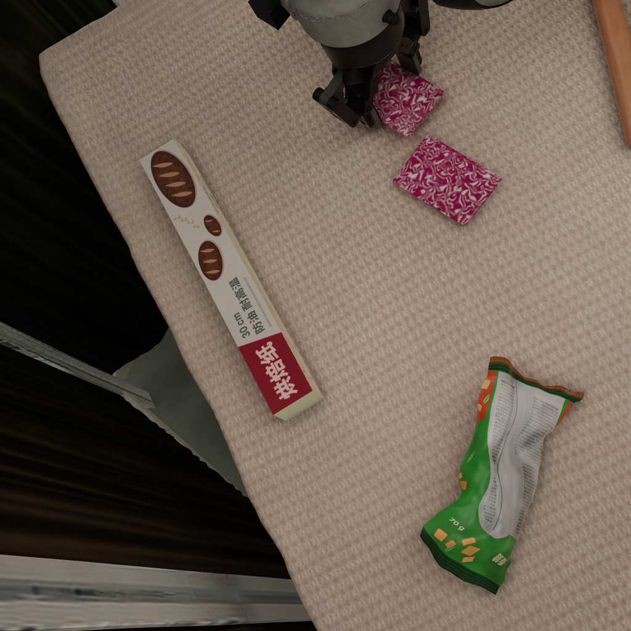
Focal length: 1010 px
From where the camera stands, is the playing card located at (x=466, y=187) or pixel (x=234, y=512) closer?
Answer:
The playing card located at (x=466, y=187).
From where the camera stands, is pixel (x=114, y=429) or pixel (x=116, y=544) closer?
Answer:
Pixel (x=116, y=544).
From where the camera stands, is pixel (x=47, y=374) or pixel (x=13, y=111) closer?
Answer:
Pixel (x=13, y=111).
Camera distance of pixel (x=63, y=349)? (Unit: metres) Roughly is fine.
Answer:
Approx. 1.5 m.
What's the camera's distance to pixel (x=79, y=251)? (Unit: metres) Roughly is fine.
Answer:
Approx. 1.4 m.
